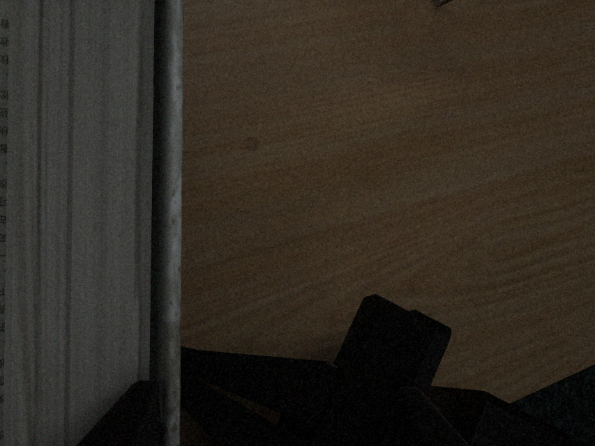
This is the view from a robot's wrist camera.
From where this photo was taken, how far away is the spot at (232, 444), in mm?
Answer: roughly 234 mm
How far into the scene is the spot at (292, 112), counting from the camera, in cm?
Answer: roughly 32.2 cm
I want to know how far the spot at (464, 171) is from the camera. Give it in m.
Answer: roughly 0.365 m
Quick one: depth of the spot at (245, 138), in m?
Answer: roughly 0.312 m
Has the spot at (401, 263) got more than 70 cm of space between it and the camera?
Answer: no
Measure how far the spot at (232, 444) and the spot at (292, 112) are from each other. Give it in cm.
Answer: roughly 14.6 cm
